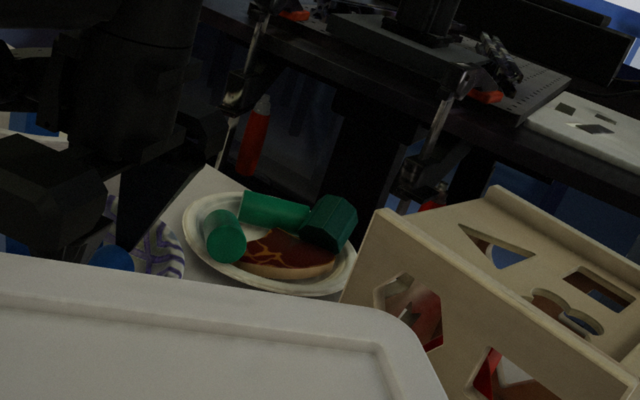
Estimate, in the real 3D scene, the distance from the white rectangular slab at (621,140) to the green cylinder at (225,239). Use mm.
423 mm
Depth estimate for the green cylinder at (225,239), please. Use mm.
456 mm
Going by depth from the camera, is the faceted green block at (338,220) the nearer one relative to the white rectangular slab at (621,140)? Yes or no?
yes
